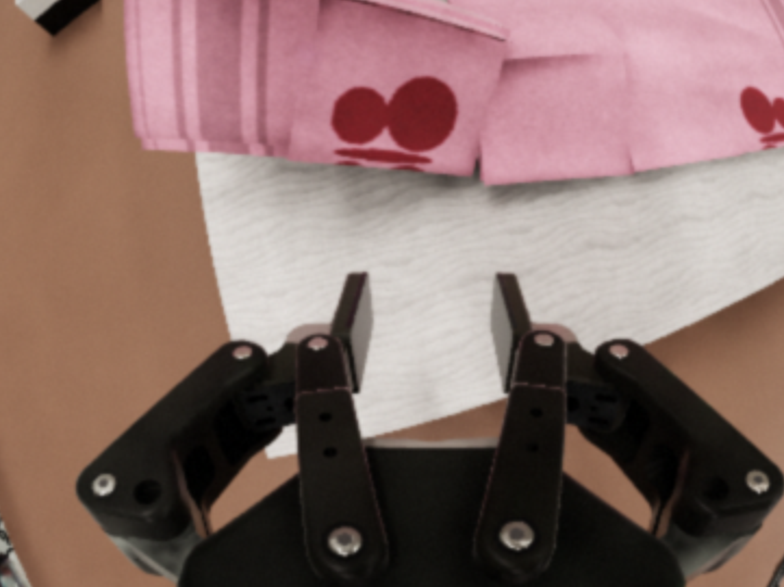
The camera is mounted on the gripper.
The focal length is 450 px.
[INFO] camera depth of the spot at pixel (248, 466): 270 millimeters.
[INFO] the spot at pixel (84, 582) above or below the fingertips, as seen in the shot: Below.
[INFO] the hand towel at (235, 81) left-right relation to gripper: Left.
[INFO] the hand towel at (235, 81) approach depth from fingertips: 38 millimeters.
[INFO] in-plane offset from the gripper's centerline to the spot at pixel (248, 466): 128 millimeters left, 173 millimeters down.
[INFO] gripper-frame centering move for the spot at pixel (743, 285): 192 millimeters right, 36 millimeters down.
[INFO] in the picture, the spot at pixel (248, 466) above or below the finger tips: Below.
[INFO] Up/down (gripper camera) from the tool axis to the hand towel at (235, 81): Up.
